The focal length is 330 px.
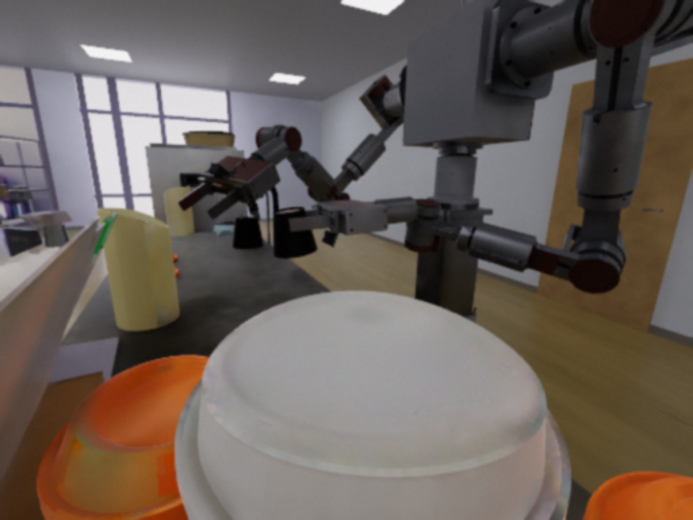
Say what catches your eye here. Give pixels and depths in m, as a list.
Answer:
- black cup (299, 241): 0.575 m
- cream candle (148, 287): 0.396 m

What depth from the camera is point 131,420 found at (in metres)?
0.135

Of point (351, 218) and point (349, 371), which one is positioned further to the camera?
point (351, 218)

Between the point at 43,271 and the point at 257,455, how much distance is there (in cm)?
12.4

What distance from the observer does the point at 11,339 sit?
10.6 cm

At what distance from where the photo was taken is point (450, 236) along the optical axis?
0.682 m

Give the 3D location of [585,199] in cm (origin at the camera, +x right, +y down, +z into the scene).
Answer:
(40.2, -10.1, 55.5)

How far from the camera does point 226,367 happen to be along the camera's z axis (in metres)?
0.076

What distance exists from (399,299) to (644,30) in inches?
22.40

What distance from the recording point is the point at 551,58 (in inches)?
22.47

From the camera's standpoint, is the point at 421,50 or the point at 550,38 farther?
the point at 421,50

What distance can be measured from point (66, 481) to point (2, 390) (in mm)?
40

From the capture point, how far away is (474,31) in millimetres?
662

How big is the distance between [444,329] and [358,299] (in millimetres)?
31

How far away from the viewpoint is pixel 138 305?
15.58 inches

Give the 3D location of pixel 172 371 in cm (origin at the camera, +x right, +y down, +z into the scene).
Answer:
(-8.8, 5.6, 16.6)

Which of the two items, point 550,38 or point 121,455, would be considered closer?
point 121,455

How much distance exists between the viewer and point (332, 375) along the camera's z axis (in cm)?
7.3
